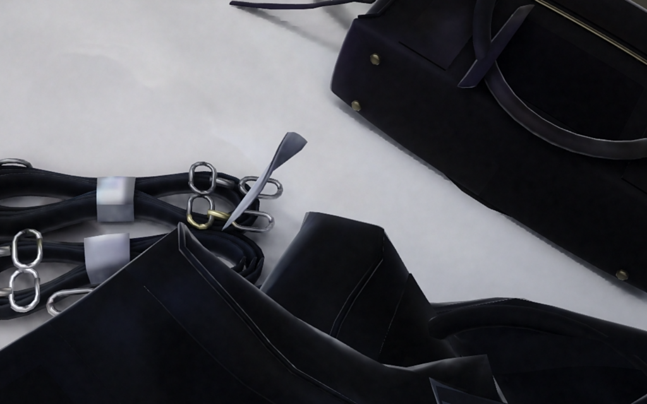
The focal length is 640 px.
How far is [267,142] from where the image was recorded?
1.607 ft

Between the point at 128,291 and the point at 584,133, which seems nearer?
the point at 128,291

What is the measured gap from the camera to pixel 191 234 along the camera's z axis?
1.041ft

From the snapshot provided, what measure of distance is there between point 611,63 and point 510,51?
80 millimetres

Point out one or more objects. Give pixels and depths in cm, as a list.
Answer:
- folded strap (96,202): 39.4 cm

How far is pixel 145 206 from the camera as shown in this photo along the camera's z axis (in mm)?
408

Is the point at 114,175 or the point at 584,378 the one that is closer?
the point at 584,378

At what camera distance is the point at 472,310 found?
0.357 meters

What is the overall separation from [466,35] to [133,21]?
272 millimetres

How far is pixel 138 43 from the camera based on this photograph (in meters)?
0.518

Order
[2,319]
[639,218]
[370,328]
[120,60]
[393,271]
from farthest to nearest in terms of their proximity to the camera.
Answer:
[120,60]
[639,218]
[2,319]
[393,271]
[370,328]

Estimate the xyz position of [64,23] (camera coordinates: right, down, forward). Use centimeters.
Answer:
(-20.8, -14.4, 51.2)

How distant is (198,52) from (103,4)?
0.091 meters

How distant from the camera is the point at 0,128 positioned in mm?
440

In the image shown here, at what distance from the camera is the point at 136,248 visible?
0.382 metres

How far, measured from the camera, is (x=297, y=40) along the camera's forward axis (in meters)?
0.567

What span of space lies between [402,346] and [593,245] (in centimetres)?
23.4

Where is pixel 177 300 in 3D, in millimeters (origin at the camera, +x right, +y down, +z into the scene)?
(-64, 43, 282)
